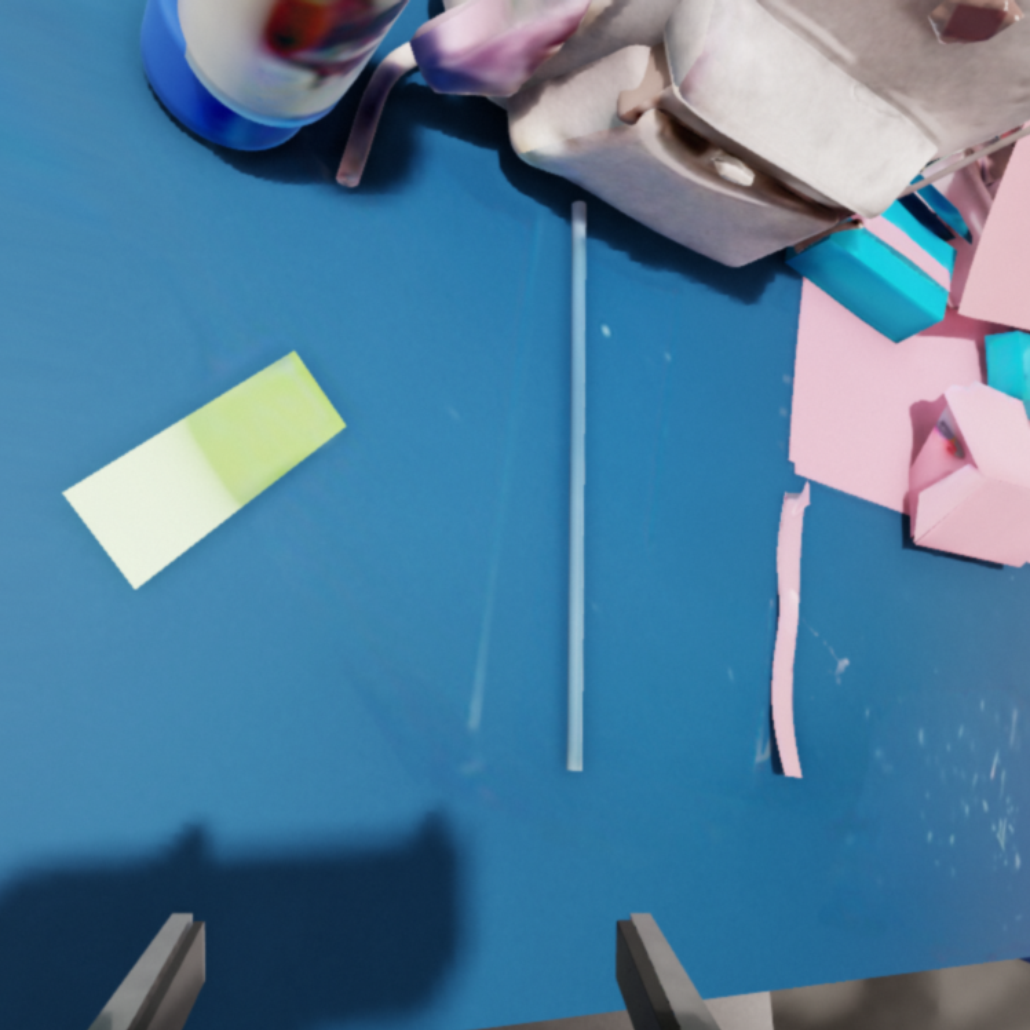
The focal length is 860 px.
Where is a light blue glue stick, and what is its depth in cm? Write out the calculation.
Position in the image: (574, 650)
Opposite edges: (574, 770), (579, 201)
Span in the image = sqrt((579 - 574)^2 + (770 - 201)^2) = 569 px
True span: about 27.5 cm
Depth = focal length * true span / span in the image = 860 * 27.5 / 569 = 41.6 cm
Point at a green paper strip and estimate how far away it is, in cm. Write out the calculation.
Position in the image: (183, 492)
Opposite edges: (99, 541), (313, 380)
Span in the image = sqrt((313 - 99)^2 + (541 - 380)^2) = 268 px
True span: about 10.6 cm
Depth = focal length * true span / span in the image = 860 * 10.6 / 268 = 34.0 cm
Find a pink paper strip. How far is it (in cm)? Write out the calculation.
Position in the image: (785, 747)
Opposite edges: (785, 775), (793, 493)
Span in the image = sqrt((793 - 785)^2 + (775 - 493)^2) = 282 px
True span: about 15.5 cm
Depth = focal length * true span / span in the image = 860 * 15.5 / 282 = 47.3 cm
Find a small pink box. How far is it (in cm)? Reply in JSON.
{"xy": [979, 490], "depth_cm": 48.9}
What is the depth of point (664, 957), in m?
0.156
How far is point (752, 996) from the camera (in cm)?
89.7
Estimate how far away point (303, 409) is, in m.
0.349
